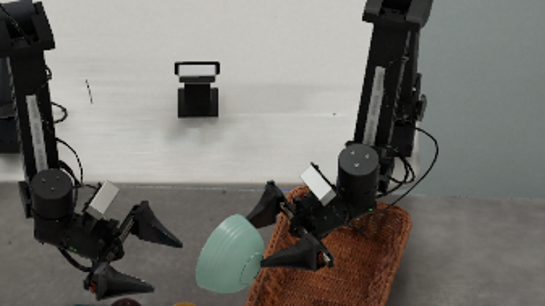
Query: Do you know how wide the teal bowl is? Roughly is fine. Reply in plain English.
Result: The width across the teal bowl works out to 12 cm.
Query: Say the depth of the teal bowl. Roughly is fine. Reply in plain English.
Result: The camera is separated from the teal bowl by 429 cm.
